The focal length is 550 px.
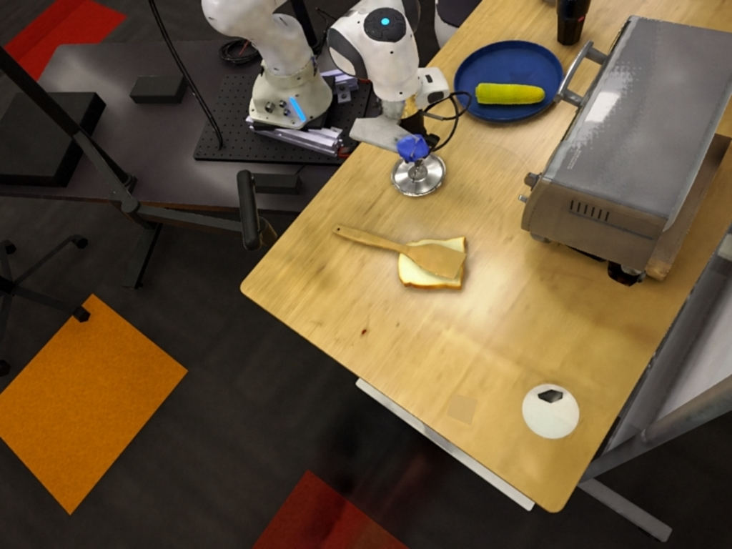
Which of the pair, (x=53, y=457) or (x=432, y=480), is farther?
(x=53, y=457)

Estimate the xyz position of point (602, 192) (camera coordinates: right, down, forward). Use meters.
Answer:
(0.355, -0.123, 0.822)

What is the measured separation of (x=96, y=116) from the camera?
1647 millimetres

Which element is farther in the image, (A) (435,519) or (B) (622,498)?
(A) (435,519)

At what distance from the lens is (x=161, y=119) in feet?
5.27

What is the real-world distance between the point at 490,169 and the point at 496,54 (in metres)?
0.34

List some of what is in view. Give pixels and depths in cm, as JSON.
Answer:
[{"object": "yellow corn cob", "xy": [511, 95], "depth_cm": 121.2}, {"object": "dark cup", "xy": [568, 26], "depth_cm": 123.7}, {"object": "wooden spatula", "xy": [444, 262], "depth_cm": 106.6}, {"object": "grey toaster oven", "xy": [654, 102], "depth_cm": 87.3}]

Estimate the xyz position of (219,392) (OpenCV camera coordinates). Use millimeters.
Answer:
(-529, 426, 1983)

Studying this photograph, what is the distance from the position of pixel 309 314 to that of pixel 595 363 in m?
0.54

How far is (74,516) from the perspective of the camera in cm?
188.6

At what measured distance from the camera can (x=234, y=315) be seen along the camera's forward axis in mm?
2112

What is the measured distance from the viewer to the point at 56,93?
166.8 centimetres

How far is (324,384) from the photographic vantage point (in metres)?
1.92

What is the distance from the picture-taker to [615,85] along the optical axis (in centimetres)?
90.7

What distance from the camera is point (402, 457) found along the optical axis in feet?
5.76

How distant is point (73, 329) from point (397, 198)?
1678 millimetres

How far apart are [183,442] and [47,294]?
975 millimetres

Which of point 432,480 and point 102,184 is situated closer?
point 102,184
